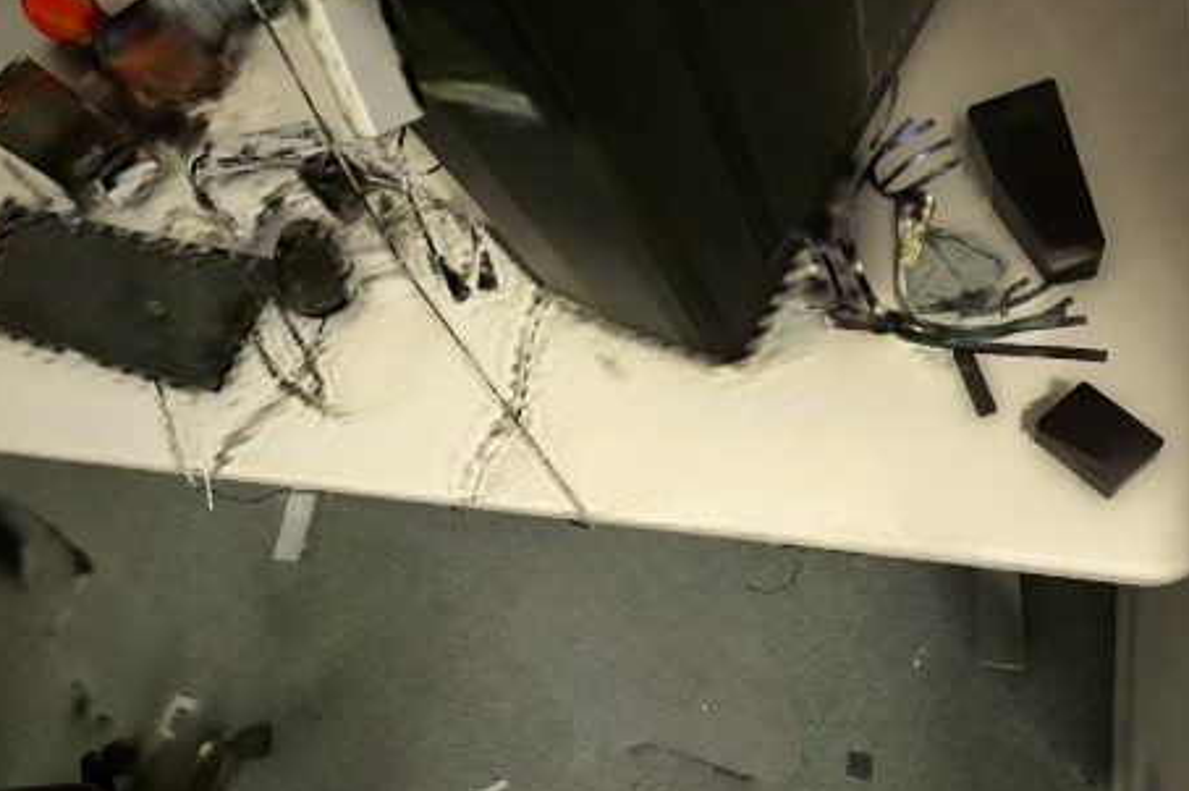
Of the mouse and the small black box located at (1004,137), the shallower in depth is the small black box.
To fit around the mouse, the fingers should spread 8 centimeters.
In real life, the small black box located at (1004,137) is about 15 centimeters long.
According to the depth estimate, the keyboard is 87 centimeters from the camera.
